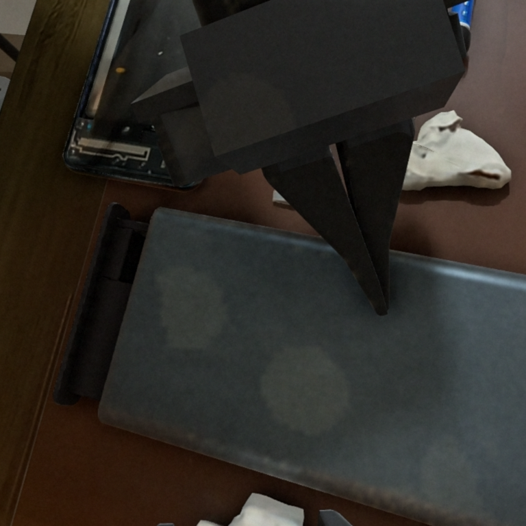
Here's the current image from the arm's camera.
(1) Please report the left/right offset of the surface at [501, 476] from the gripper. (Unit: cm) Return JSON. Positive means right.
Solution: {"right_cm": 9.2}
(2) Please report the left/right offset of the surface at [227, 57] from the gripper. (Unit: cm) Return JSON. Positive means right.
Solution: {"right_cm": -0.3}
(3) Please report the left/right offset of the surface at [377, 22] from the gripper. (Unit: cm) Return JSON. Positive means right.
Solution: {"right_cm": 2.1}
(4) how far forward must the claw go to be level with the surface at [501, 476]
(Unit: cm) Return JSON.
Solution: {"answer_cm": 9.4}
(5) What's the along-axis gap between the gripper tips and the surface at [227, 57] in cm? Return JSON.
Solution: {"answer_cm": 2.5}
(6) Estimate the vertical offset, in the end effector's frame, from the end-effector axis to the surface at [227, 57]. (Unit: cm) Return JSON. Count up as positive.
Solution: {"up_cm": 8.0}
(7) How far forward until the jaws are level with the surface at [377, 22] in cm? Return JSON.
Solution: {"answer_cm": 2.1}
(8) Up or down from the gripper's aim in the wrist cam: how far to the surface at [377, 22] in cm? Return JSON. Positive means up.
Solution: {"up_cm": 8.6}
